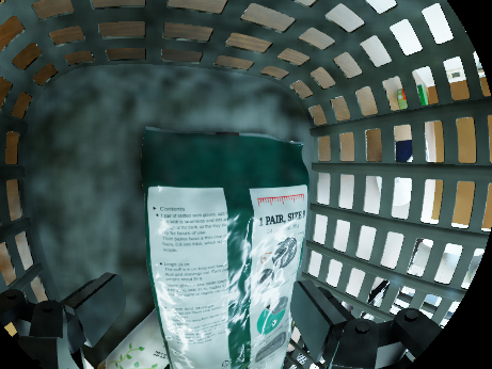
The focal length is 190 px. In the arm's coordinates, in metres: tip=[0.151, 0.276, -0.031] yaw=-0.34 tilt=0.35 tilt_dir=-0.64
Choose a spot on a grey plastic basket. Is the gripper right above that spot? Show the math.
Grey plastic basket: at (86, 185)
Where the gripper would land: (194, 268)
Error right in the image ≈ -0.072 m
Error up in the image ≈ 0.050 m
Image right, in the arm's axes = (cos(yaw), sin(yaw)) = (cos(-0.34), sin(-0.34)) = (0.943, -0.333)
Image up, in the arm's axes = (-sin(yaw), cos(yaw)) = (0.333, 0.943)
Move = error right × image right + error up × image up = -0.072 × (0.943, -0.333) + 0.050 × (0.333, 0.943) = (-0.051, 0.071) m
Goal = tip + move = (0.151, 0.276) + (-0.051, 0.071) = (0.100, 0.347) m
Distance to move = √((-0.051)² + 0.071²) = 0.087 m
Lined up (within 0.02 m)? 0.087 ≥ 0.02, so no
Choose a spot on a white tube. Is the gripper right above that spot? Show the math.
White tube: at (144, 343)
Where the gripper would land: (194, 268)
Error right in the image ≈ -0.046 m
Error up in the image ≈ -0.076 m
Image right, in the arm's axes = (cos(yaw), sin(yaw)) = (cos(-0.34), sin(-0.34)) = (0.943, -0.333)
Image up, in the arm's axes = (-sin(yaw), cos(yaw)) = (0.333, 0.943)
Move = error right × image right + error up × image up = -0.046 × (0.943, -0.333) + (-0.076) × (0.333, 0.943) = (-0.069, -0.056) m
Goal = tip + move = (0.151, 0.276) + (-0.069, -0.056) = (0.082, 0.220) m
Distance to move = √((-0.069)² + (-0.056)²) = 0.089 m
Lined up (within 0.02 m)? 0.089 ≥ 0.02, so no
